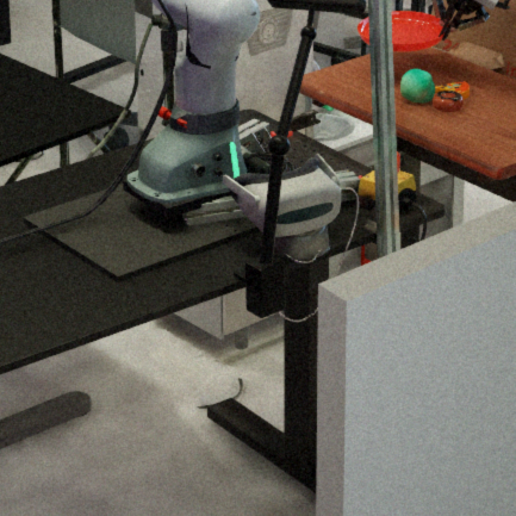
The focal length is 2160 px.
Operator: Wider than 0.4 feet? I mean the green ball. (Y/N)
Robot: N
